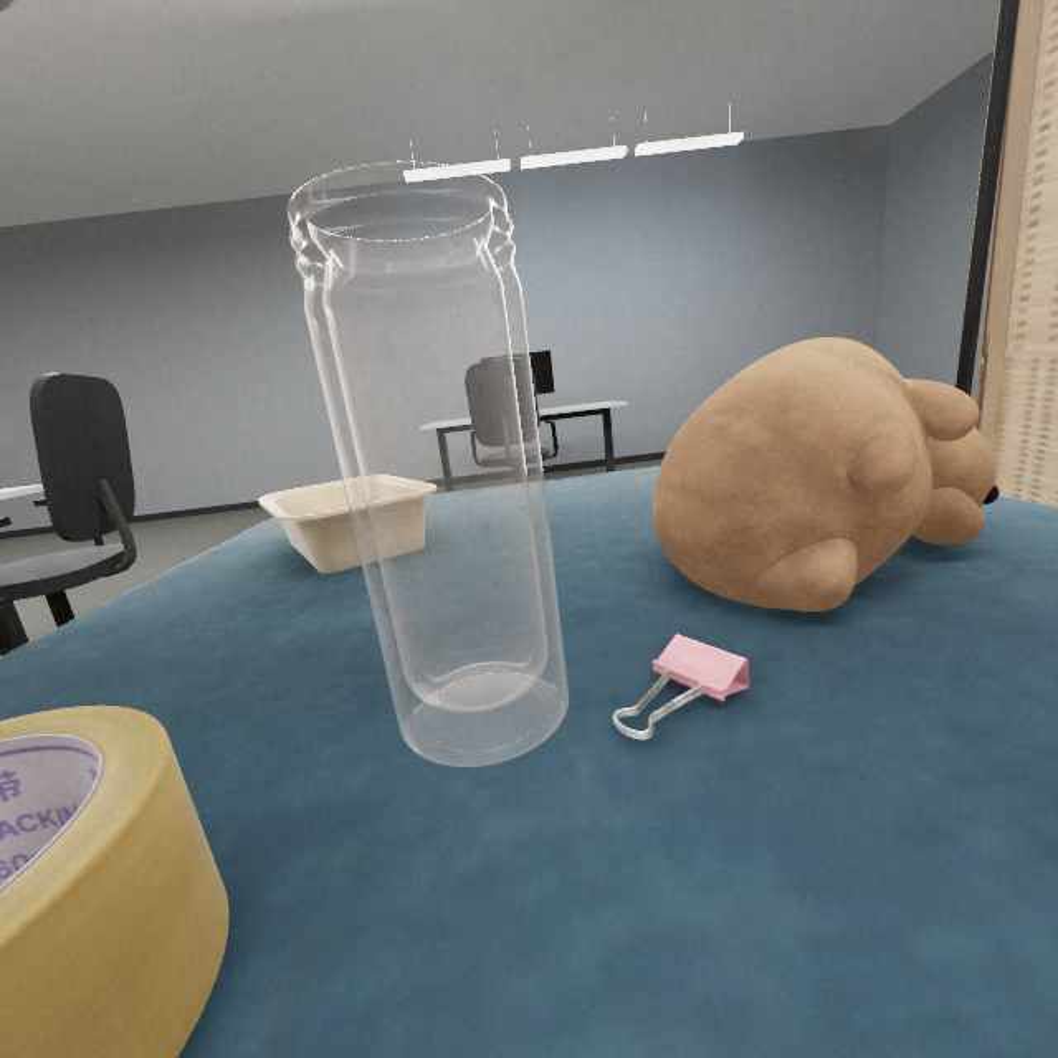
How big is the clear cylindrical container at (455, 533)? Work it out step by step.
Real size ≈ 17.0 cm
Edges: (386, 162), (506, 760)
Apparent size = √((506 - 386)² + (760 - 162)²) = 610 px
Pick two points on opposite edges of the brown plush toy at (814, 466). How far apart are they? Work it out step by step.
Real size ≈ 12.5 cm
Edges: (761, 359), (868, 575)
Apparent size = √((868 - 761)² + (575 - 359)²) = 241 px
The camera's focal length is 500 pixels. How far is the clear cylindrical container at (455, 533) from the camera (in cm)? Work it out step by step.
Distance = focal length · real size / apparent size = 500 · 17.0 / 610 = 13.9 cm
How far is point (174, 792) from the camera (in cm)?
11.0
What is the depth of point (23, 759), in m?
0.13
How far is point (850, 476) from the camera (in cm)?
22.4
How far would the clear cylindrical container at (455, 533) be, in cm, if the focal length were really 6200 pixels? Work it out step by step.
Distance = focal length · real size / apparent size = 6200 · 17.0 / 610 = 172.8 cm
